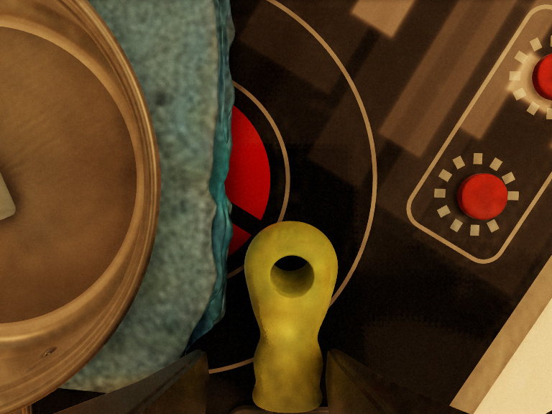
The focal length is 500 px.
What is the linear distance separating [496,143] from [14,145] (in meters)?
0.125

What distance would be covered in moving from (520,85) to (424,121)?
1.06 inches

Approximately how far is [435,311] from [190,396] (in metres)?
0.070

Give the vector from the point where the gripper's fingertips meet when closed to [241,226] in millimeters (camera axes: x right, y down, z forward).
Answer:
(-7, -35, 7)

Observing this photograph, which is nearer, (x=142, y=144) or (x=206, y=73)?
(x=142, y=144)

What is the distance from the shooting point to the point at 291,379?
121 millimetres

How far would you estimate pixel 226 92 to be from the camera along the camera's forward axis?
0.129m

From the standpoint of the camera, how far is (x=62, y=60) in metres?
0.124

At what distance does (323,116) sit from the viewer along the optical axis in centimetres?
13.3

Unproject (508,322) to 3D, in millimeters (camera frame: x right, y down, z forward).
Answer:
(64, 32, 137)

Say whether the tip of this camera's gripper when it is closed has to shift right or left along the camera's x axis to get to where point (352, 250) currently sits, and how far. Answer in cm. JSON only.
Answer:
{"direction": "right", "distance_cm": 2.3}

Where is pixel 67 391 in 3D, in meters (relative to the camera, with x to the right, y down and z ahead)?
(-0.058, 0.051, 0.139)

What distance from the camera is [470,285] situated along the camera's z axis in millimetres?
136

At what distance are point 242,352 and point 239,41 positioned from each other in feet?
0.276

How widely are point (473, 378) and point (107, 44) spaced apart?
0.124 m

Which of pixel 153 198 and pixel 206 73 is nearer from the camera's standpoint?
pixel 153 198

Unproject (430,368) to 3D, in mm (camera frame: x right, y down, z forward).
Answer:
(43, 45, 138)

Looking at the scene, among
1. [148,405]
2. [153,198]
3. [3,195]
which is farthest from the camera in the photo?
[3,195]

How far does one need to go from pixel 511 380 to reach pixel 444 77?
8.7cm

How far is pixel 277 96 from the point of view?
5.24 inches

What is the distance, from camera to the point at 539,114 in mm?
133

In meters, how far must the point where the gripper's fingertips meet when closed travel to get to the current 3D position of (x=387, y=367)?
0.034

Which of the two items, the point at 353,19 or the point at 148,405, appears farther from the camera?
the point at 353,19

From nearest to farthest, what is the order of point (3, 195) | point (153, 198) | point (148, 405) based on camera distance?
1. point (148, 405)
2. point (153, 198)
3. point (3, 195)

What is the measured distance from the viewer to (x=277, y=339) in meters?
0.120

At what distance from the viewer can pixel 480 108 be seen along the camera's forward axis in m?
0.133
